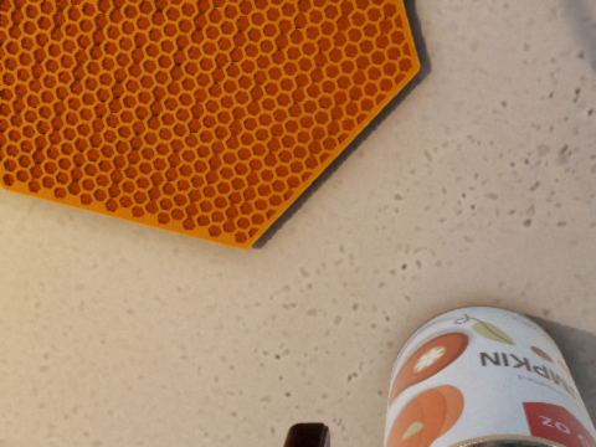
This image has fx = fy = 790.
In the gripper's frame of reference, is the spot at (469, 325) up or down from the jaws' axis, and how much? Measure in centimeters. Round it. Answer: 2 cm down
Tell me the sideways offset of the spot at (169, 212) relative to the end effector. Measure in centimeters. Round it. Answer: 12 cm left
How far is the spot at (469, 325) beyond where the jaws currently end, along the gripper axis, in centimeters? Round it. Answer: 13 cm
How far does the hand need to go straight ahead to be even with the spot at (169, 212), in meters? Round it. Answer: 0.15 m
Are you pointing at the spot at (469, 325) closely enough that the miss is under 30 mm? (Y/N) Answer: Y
